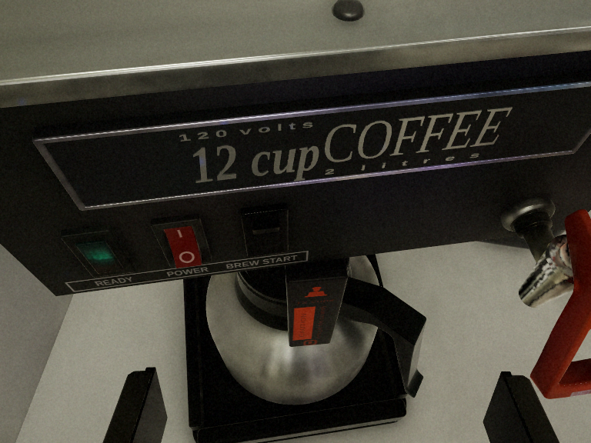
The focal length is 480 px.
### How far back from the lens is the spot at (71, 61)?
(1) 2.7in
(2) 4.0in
(2)

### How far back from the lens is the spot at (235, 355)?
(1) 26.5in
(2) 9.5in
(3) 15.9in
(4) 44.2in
(3)

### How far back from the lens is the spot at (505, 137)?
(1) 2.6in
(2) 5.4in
(2)

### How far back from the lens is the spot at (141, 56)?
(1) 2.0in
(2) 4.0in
(2)

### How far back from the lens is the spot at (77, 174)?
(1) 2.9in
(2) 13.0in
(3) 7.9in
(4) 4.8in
(4)

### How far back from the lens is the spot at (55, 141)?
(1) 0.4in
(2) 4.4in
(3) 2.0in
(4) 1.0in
(2)

